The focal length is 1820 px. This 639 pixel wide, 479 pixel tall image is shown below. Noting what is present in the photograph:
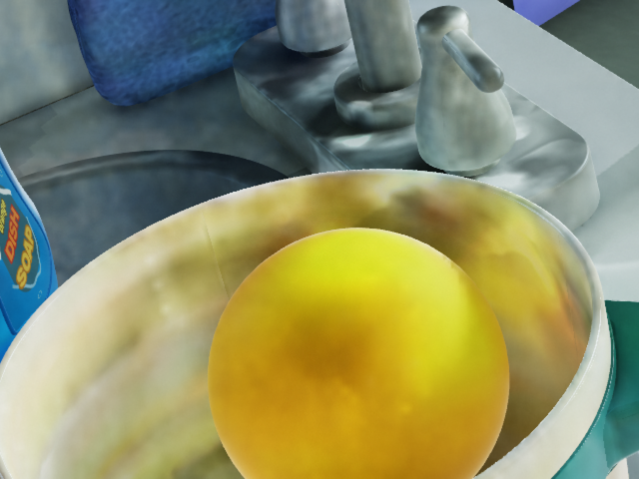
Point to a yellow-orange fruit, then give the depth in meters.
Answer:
(324, 401), 0.352 meters

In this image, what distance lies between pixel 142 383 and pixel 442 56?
5.60 inches

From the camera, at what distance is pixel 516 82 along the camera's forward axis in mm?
589

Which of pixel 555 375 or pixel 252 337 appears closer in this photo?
pixel 252 337

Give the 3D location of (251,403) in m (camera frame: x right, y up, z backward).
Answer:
(-0.014, -0.033, -0.360)

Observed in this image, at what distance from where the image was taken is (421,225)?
39.9cm

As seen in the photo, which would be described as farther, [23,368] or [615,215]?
[615,215]

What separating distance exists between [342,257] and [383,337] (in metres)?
0.021

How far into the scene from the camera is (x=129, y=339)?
1.318ft

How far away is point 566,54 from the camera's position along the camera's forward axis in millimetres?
597

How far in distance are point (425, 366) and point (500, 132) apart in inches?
6.53

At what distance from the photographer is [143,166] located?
1.950ft

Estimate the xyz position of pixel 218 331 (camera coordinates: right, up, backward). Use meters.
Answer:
(-0.021, -0.019, -0.375)

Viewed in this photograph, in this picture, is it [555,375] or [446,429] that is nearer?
[446,429]

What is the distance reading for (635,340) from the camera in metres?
0.349

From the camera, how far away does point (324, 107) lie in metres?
0.570

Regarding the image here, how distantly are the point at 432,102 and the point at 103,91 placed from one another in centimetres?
16.1

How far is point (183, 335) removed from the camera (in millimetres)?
411
